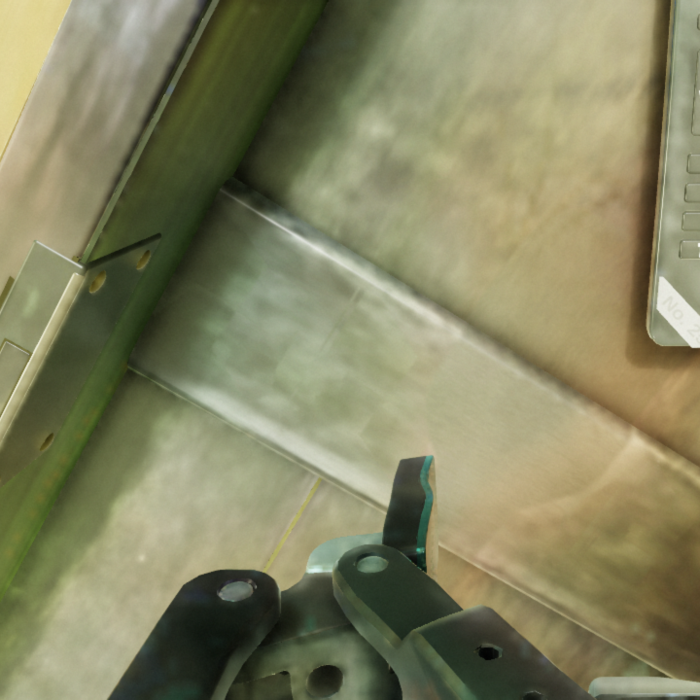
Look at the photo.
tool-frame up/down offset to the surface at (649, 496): down: 4.4 cm
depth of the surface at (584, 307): 25.1 cm
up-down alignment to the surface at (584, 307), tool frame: up: 1.7 cm
